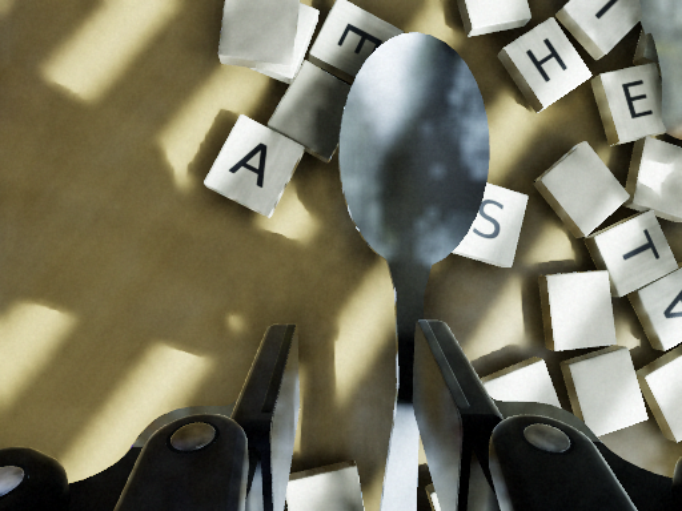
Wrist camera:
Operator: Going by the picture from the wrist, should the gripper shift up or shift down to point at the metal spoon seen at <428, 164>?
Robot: up
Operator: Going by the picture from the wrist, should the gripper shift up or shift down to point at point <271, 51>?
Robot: up
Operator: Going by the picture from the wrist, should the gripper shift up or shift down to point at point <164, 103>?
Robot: up
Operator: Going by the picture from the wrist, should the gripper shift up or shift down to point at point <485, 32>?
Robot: up
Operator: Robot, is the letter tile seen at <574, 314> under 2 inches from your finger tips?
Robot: no
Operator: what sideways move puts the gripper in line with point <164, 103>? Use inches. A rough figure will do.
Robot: left 2
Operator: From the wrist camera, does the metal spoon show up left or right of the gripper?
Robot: right
